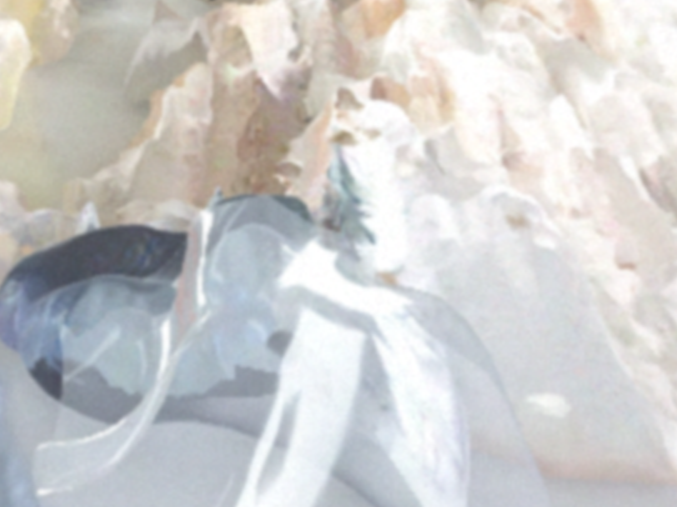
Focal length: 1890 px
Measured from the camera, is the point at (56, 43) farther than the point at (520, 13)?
Yes
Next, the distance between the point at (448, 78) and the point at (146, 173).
15.2 centimeters
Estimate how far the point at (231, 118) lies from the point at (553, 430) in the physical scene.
26.2 centimeters
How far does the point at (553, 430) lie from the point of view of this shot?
72.8 centimeters
